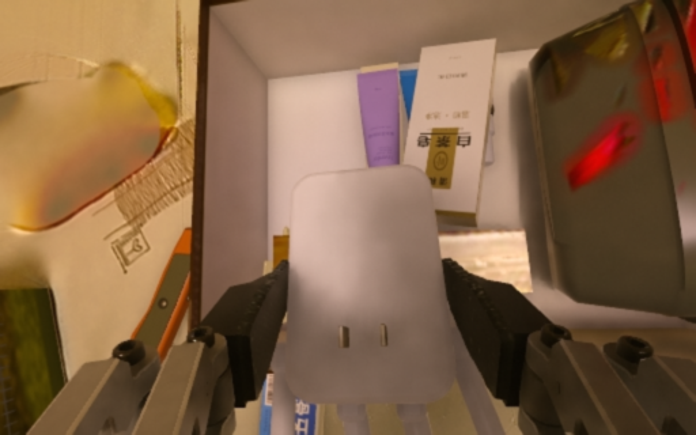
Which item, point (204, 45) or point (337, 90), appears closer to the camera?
point (204, 45)

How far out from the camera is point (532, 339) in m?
0.071

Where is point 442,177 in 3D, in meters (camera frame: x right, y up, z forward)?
(0.067, 0.028, 0.237)

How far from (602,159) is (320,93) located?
23.3cm

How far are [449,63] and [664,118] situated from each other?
0.137 m

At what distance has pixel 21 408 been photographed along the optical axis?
0.279 metres

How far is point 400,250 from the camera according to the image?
11.9cm

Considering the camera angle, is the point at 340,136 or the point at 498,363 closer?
the point at 498,363

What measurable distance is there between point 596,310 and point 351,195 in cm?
25.3

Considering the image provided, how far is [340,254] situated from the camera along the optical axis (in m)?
0.122

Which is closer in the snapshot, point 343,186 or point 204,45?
point 343,186

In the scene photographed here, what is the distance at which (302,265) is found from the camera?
12.2 cm

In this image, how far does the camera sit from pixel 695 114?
173mm

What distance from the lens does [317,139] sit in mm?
316

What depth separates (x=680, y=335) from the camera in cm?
23.3

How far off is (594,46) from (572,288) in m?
0.152

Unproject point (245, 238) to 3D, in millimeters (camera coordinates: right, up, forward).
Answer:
(-82, -17, 266)
